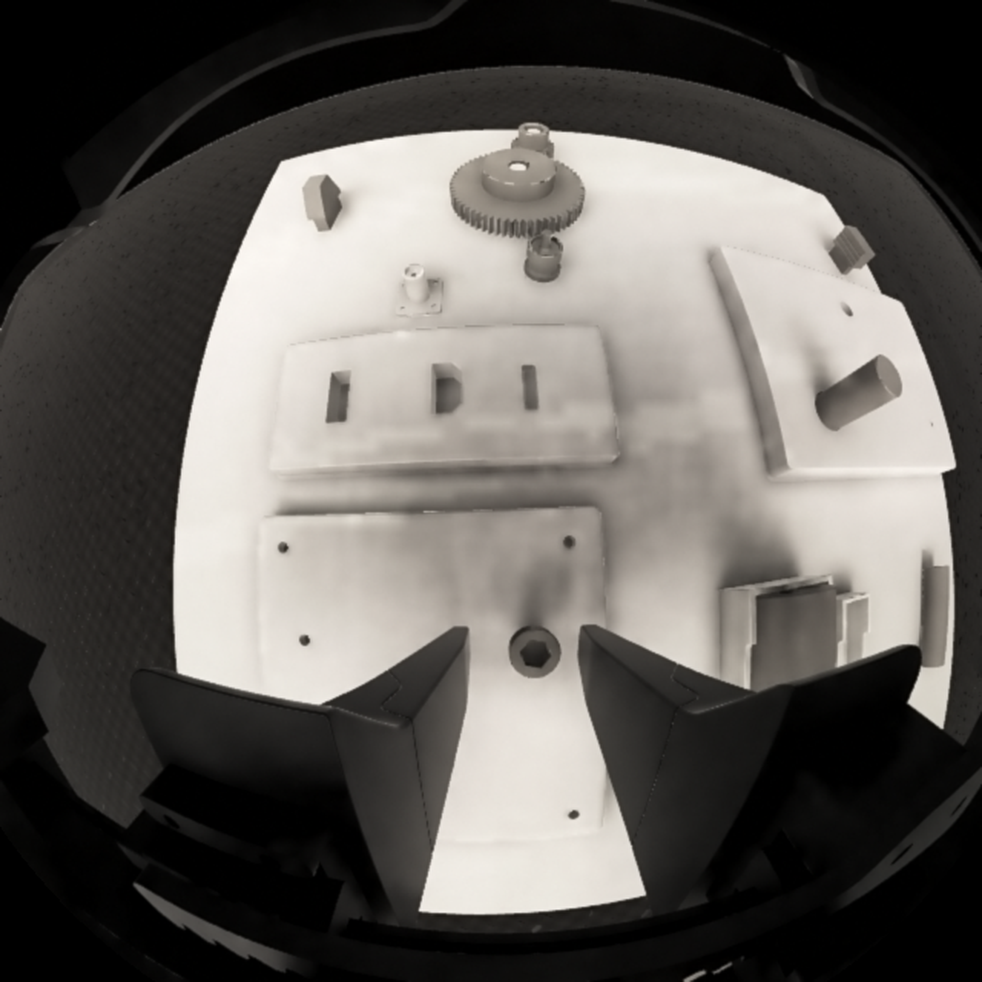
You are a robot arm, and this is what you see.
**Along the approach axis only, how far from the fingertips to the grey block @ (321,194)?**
Around 5.6 cm to go.

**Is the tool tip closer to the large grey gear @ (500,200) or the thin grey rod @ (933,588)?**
Pretty sure it's the large grey gear.

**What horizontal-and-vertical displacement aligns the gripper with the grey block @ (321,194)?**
Move 8.5 cm left and 16.6 cm up.

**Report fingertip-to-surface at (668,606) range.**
About 5.4 cm straight-line.

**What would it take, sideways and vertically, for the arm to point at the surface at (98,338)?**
Go 25.3 cm left and 12.7 cm up.

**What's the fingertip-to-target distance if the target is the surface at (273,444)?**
The surface at (273,444) is 10.4 cm away.

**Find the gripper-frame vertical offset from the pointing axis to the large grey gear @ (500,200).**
The gripper should go 16.0 cm up.

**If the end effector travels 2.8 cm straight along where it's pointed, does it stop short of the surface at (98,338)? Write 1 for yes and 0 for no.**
1

